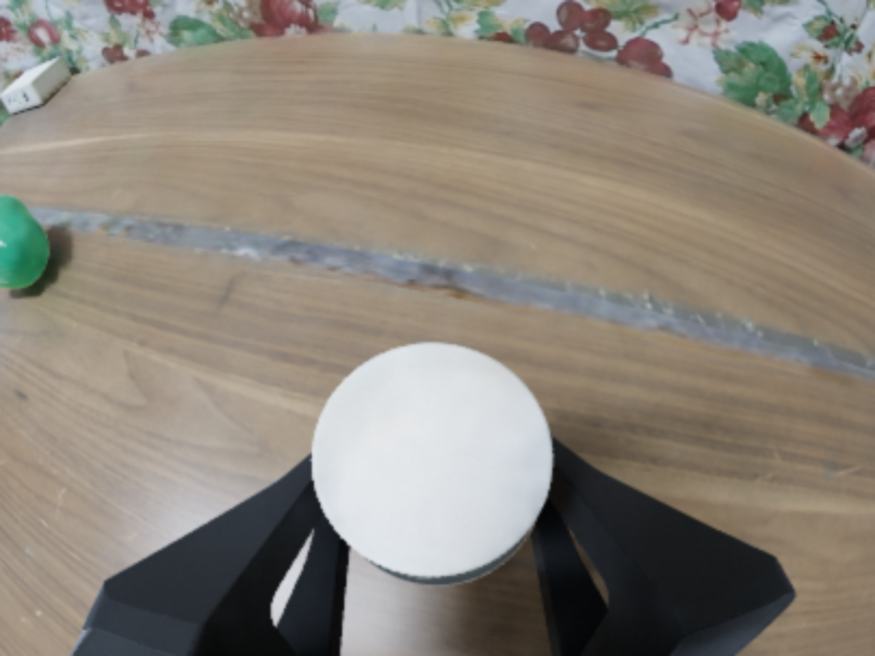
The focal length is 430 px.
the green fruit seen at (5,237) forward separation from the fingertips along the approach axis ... 11 centimetres.
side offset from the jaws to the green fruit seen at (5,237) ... Left by 29 centimetres.
